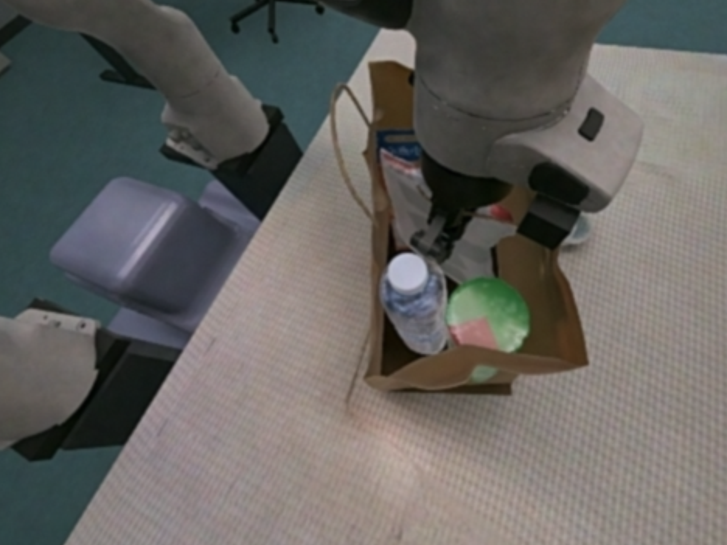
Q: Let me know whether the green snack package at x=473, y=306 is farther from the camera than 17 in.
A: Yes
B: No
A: B: No
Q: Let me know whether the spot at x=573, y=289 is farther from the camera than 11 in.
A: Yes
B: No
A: A: Yes
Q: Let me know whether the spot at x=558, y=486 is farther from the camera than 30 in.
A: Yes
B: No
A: B: No
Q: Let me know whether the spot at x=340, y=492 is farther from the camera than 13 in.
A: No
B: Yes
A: B: Yes
